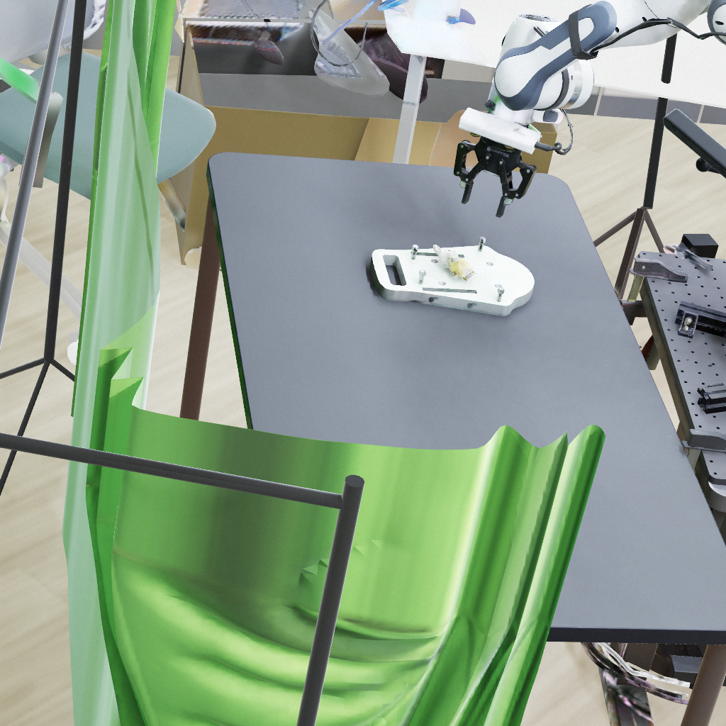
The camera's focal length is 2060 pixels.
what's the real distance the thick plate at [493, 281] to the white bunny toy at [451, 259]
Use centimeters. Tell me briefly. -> Roughly 9 centimetres.
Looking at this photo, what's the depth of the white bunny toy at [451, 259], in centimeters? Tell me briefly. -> Somewhere near 351 centimetres.
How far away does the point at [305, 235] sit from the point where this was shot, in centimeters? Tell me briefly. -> 360 centimetres from the camera.
